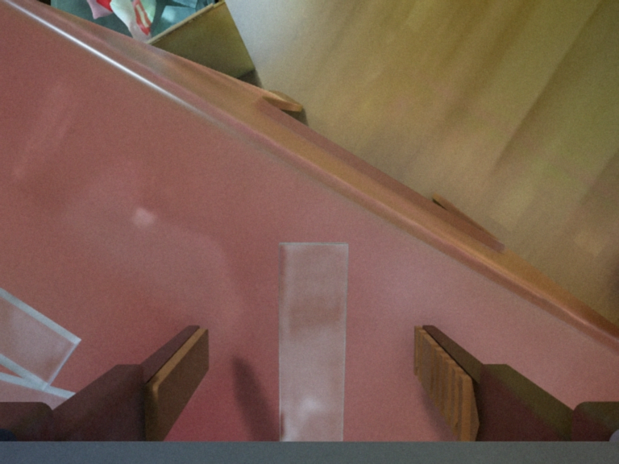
Operator: From the camera's point of view, is the spot at column 469, row 178 more than 40 inches away? Return a boolean.
Robot: False
Operator: Could you estimate how far the spot at column 431, row 95 is from the camera? (Unit: inches)
Robot: About 24.5 inches.
Operator: Who is nearer to the camera, the spot at column 204, row 412 or the spot at column 395, row 138?
Robot: The spot at column 204, row 412.
Operator: camera to the spot at column 98, row 303 distance pls
(Unit: inches)
Robot: About 5.4 inches.
Operator: Depth-wise, which is further back, the spot at column 564, row 171 or the spot at column 173, row 299?
Robot: The spot at column 564, row 171.
